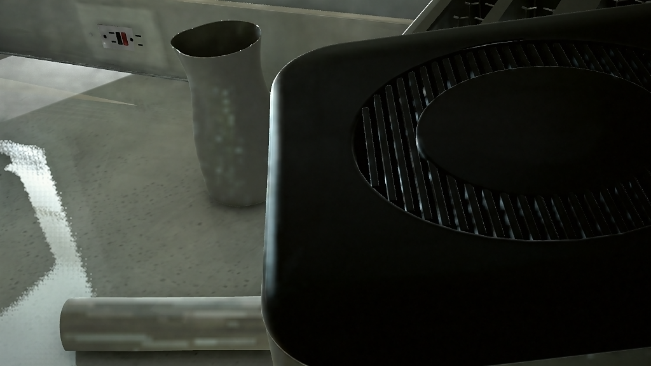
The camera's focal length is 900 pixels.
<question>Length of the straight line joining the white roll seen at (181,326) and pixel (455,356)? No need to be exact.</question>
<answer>~49 centimetres</answer>
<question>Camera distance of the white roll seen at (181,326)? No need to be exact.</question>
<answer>~68 centimetres</answer>
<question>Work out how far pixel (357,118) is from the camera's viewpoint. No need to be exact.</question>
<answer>~30 centimetres</answer>
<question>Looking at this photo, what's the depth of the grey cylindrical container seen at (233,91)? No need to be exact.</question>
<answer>~80 centimetres</answer>
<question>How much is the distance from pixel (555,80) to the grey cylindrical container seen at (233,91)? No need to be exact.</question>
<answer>~53 centimetres</answer>
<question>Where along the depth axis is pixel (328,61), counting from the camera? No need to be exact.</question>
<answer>~33 centimetres</answer>
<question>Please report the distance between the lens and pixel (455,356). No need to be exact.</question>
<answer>~21 centimetres</answer>
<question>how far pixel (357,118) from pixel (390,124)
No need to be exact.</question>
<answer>~1 centimetre</answer>
